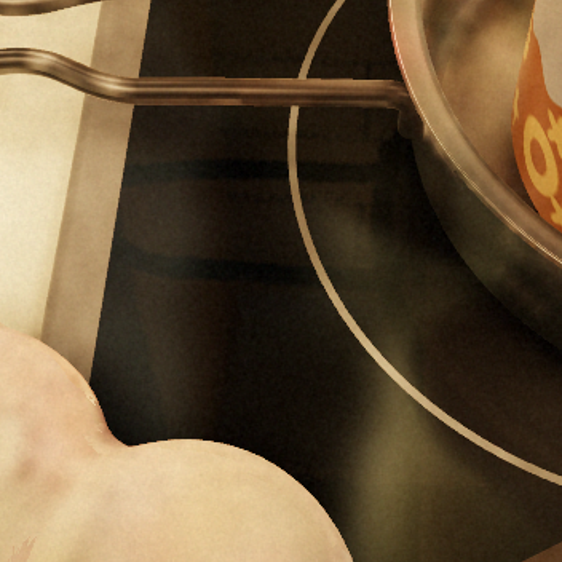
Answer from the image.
Input: Depth reading at the silver pot at (451, 51)?
1. 25.8 cm 2. 18.4 cm 3. 13.1 cm
Output: 2
Input: Depth reading at the spot at (142, 383)?
1. 7.9 cm 2. 3.9 cm 3. 32.5 cm 4. 16.1 cm
Output: 4
Input: Depth reading at the spot at (136, 21)?
1. 6.5 cm 2. 11.1 cm 3. 18.9 cm
Output: 3
